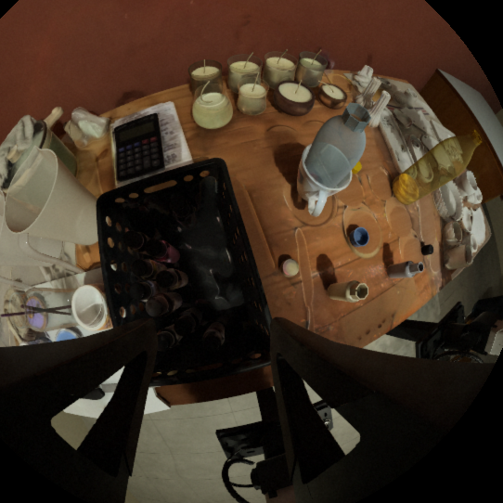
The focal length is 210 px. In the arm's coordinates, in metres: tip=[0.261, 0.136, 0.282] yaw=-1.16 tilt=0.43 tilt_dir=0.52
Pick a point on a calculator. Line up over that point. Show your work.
Calculator: at (131, 138)
Going straight down, the gripper lands at: (227, 295)
Offset right in the image ~ -0.194 m
Offset up in the image ~ 0.293 m
Image right, in the arm's axes = (cos(yaw), sin(yaw)) = (cos(-1.16), sin(-1.16)) = (0.399, -0.917)
Image up, in the arm's axes = (-sin(yaw), cos(yaw)) = (0.917, 0.399)
Move = offset right * image right + offset up * image up = -0.194 * (0.399, -0.917) + 0.293 * (0.917, 0.399) = (0.191, 0.295) m
Target = tip + move = (0.261, 0.136) + (0.191, 0.295) = (0.452, 0.431) m
Distance to move = sqrt(0.191**2 + 0.295**2) = 0.351 m
Already lined up (within 0.02 m)? 0.351 >= 0.02, so no
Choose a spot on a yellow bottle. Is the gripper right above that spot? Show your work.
Yellow bottle: at (426, 178)
Going straight down, the gripper lands at: (227, 295)
Offset right in the image ~ 0.363 m
Offset up in the image ~ 0.170 m
Image right, in the arm's axes = (cos(yaw), sin(yaw)) = (cos(-1.16), sin(-1.16)) = (0.399, -0.917)
Image up, in the arm's axes = (-sin(yaw), cos(yaw)) = (0.917, 0.399)
Move = offset right * image right + offset up * image up = 0.363 * (0.399, -0.917) + 0.170 * (0.917, 0.399) = (0.301, -0.265) m
Target = tip + move = (0.261, 0.136) + (0.301, -0.265) = (0.562, -0.129) m
Distance to move = sqrt(0.301**2 + (-0.265)**2) = 0.401 m
Lined up (within 0.02 m)? 0.401 >= 0.02, so no
